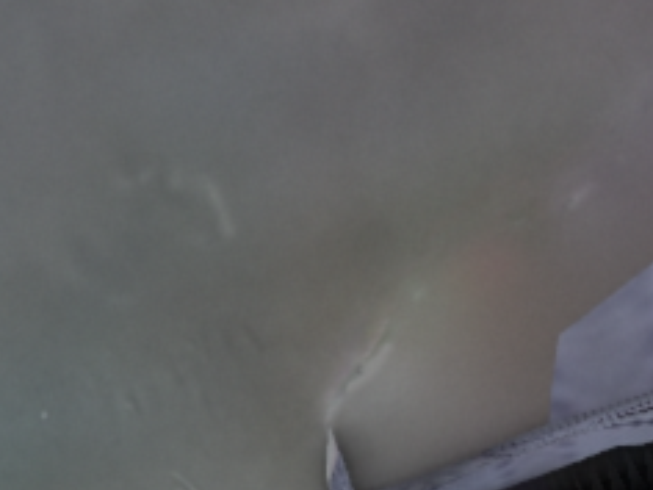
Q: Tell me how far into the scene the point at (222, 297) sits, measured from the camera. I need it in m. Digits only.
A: 1.63
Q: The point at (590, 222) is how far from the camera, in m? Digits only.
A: 1.66
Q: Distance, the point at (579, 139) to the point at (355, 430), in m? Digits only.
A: 0.29
